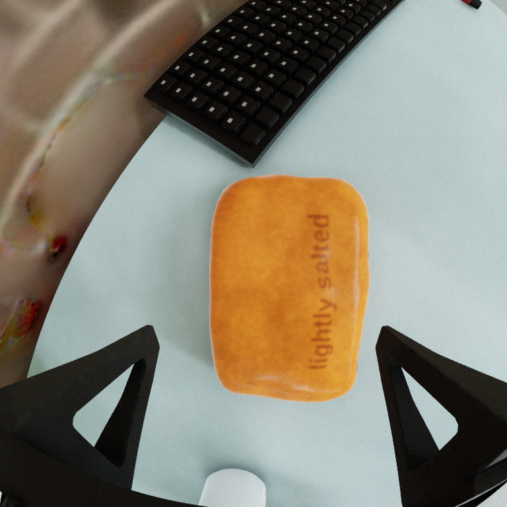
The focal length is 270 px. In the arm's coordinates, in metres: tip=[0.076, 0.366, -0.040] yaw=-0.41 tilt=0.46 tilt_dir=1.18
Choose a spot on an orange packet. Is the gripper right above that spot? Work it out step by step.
Orange packet: at (274, 342)
Going straight down, the gripper lands at: (268, 322)
Error right in the picture: about 0.004 m
Error up in the picture: about -0.011 m
Picture right, in the arm's axes = (cos(yaw), sin(yaw)) = (cos(-0.41), sin(-0.41)) = (0.917, -0.399)
Picture up, in the arm's axes = (-sin(yaw), cos(yaw)) = (0.399, 0.917)
Move = error right * picture right + error up * picture up = 0.004 * (0.917, -0.399) + (-0.011) * (0.399, 0.917) = (-0.001, -0.012) m
Target = tip + move = (0.076, 0.366) + (-0.001, -0.012) = (0.075, 0.354) m
Length of the move = sqrt((-0.001)^2 + (-0.012)^2) = 0.012 m
Lined up (within 0.02 m)? 0.012 < 0.02, so yes
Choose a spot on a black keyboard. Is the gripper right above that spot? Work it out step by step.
Black keyboard: at (244, 99)
Going straight down, the gripper lands at: (268, 322)
Error right in the picture: about -0.021 m
Error up in the picture: about 0.165 m
Picture right, in the arm's axes = (cos(yaw), sin(yaw)) = (cos(-0.41), sin(-0.41)) = (0.917, -0.399)
Picture up, in the arm's axes = (-sin(yaw), cos(yaw)) = (0.399, 0.917)
Move = error right * picture right + error up * picture up = -0.021 * (0.917, -0.399) + 0.165 * (0.399, 0.917) = (0.047, 0.160) m
Target = tip + move = (0.076, 0.366) + (0.047, 0.160) = (0.123, 0.526) m
Length of the move = sqrt(0.047^2 + 0.160^2) = 0.167 m
Lined up (within 0.02 m)? 0.167 >= 0.02, so no
